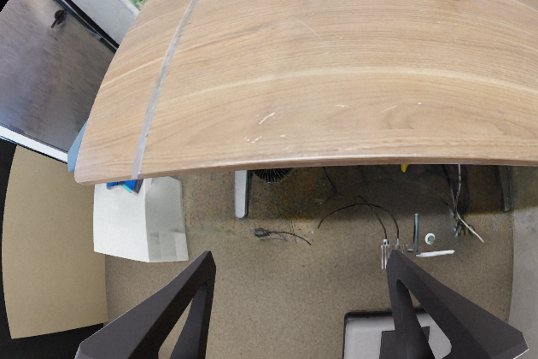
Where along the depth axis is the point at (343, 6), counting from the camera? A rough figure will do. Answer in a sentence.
The depth at the point at (343, 6) is 28 cm.
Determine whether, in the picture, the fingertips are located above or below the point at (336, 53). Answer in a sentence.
The fingertips appear below the point at (336, 53) in the picture.
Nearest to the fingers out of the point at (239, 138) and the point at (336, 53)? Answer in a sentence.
Of the point at (239, 138) and the point at (336, 53), the one closer to the gripper's fingertips is the point at (239, 138).
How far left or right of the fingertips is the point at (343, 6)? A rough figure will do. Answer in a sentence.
The lateral offset of the point at (343, 6) from the gripper fingertips is 7 cm right.
